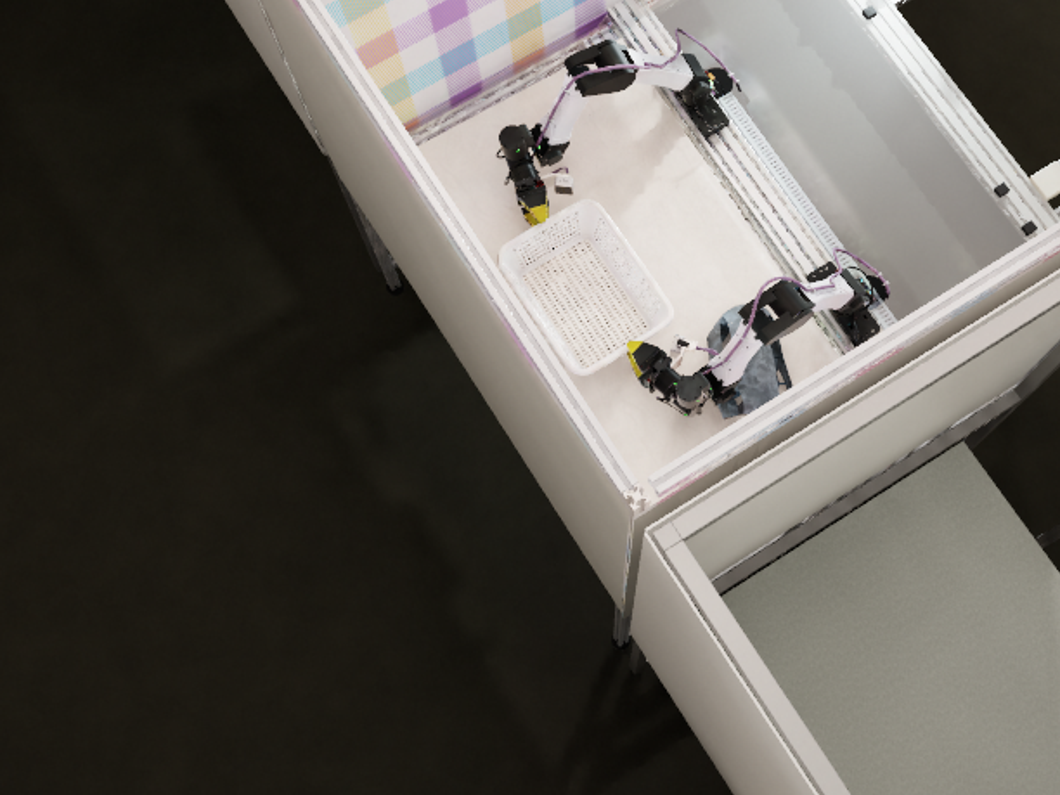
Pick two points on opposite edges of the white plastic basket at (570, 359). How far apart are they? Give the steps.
Actual span ≈ 26.9 cm
Edges: (535, 320), (635, 252)
Apparent span = √((635 − 535)² + (320 − 252)²) = 121 px
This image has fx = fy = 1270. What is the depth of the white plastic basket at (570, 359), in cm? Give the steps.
Depth = focal length × actual span ÷ apparent span = 1270 × 26.9 ÷ 121 = 282.3 cm
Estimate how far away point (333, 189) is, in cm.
375.8
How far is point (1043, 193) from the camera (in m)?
2.950
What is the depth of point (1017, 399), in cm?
289.0
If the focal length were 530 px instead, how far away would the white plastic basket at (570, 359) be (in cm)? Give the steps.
Depth = focal length × actual span ÷ apparent span = 530 × 26.9 ÷ 121 = 117.8 cm
